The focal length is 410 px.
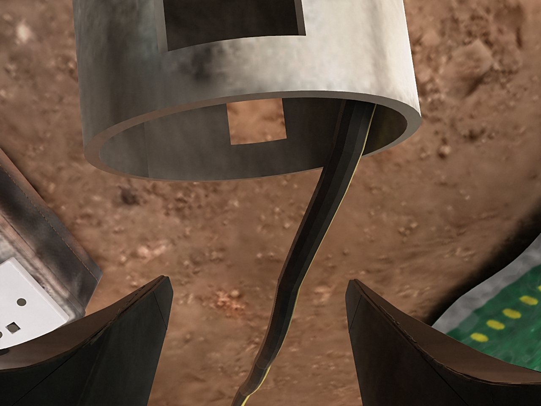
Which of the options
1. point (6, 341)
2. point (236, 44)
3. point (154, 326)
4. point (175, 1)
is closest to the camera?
point (236, 44)

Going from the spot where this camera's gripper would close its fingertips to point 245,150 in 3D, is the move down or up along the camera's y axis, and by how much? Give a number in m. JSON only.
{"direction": "up", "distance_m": 0.039}

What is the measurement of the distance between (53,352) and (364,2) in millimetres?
81

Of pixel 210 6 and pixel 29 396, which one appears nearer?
pixel 29 396

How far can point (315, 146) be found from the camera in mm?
104

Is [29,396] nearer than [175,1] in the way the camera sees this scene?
Yes

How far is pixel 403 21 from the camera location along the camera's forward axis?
0.066 m

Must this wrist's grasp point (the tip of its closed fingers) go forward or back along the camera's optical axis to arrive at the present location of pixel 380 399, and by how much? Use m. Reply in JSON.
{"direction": "back", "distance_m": 0.035}

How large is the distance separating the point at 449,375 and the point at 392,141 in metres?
0.045

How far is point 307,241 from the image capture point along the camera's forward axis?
103 millimetres

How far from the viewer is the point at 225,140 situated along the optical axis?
4.24 inches

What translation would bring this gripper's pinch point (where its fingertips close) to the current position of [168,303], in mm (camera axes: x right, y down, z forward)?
(-32, 11, 2)

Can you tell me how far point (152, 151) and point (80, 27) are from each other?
3.5 centimetres

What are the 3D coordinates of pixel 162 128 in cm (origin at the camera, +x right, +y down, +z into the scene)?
(-2.6, -1.8, 9.9)

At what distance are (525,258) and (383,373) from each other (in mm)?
220

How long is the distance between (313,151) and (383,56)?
0.047m

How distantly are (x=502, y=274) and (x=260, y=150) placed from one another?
245 millimetres

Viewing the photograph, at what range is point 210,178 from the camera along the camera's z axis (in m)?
0.105

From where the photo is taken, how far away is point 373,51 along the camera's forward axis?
0.186 feet

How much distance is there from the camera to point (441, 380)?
0.074 meters

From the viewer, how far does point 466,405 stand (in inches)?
2.58

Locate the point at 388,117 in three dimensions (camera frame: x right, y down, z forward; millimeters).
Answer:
(24, -18, 85)

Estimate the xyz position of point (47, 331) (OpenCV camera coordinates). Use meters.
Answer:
(-0.116, 0.067, 0.214)

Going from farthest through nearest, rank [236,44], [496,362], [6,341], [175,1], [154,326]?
[6,341]
[154,326]
[175,1]
[496,362]
[236,44]

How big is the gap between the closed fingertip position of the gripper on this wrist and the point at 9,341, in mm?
154

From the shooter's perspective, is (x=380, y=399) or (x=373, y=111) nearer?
(x=373, y=111)

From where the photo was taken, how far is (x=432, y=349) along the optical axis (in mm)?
85
